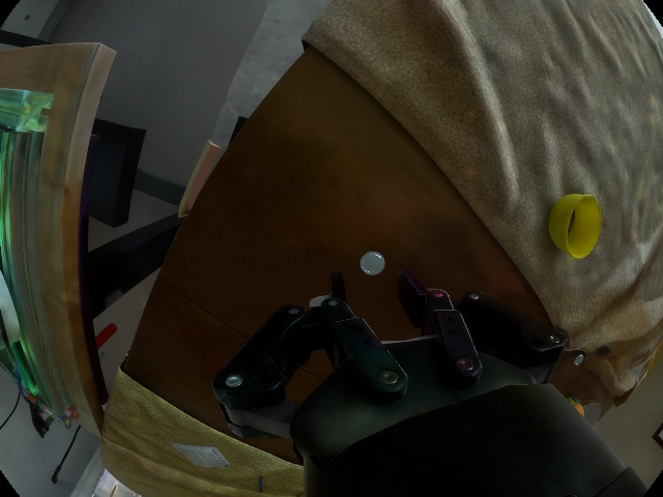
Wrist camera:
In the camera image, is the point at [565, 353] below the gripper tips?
Yes
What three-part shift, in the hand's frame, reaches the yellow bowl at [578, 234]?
Right 22 centimetres, then up 3 centimetres, then forward 2 centimetres
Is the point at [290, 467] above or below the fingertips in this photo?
Below
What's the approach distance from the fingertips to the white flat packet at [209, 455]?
3 centimetres
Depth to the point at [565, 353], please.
26 centimetres
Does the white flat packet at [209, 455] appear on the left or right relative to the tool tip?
Left
